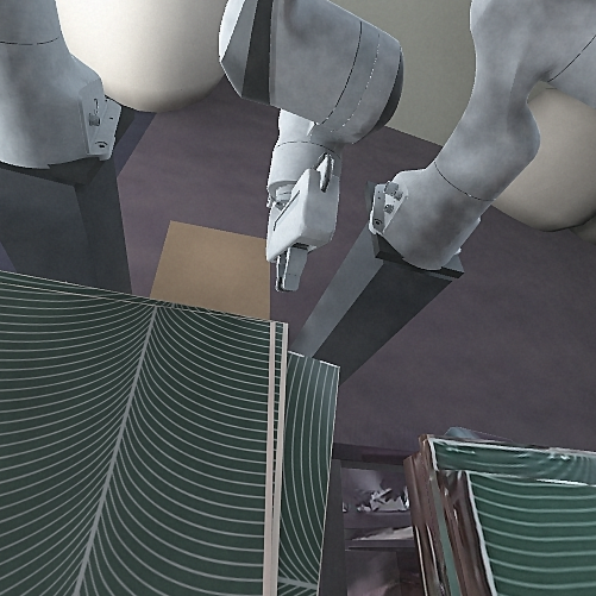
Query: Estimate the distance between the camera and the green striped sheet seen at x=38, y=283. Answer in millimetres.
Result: That's 387 millimetres.
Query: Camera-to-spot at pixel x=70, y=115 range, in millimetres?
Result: Looks like 430 millimetres.
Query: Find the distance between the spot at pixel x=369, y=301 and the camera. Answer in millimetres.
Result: Somewhere near 656 millimetres.
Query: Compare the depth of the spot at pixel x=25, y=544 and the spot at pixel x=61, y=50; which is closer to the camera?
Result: The spot at pixel x=25, y=544 sits closer.
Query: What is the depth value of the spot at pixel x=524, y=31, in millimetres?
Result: The depth is 347 millimetres.
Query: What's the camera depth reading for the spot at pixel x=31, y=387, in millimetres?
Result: About 323 millimetres from the camera.
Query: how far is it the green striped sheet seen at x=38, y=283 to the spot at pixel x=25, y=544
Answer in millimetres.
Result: 260 millimetres
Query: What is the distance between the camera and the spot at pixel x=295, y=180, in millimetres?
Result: Depth: 375 millimetres.
